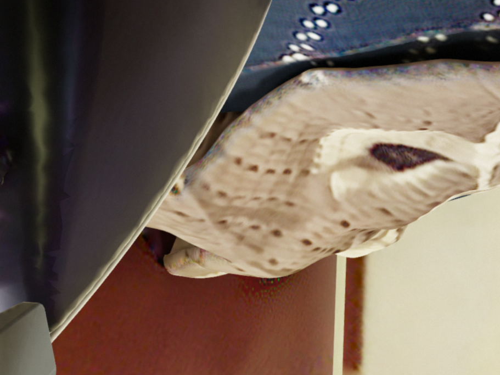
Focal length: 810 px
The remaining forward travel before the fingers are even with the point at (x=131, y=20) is 52 millimetres.
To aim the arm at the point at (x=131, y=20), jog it 45 millimetres left and 30 millimetres up.
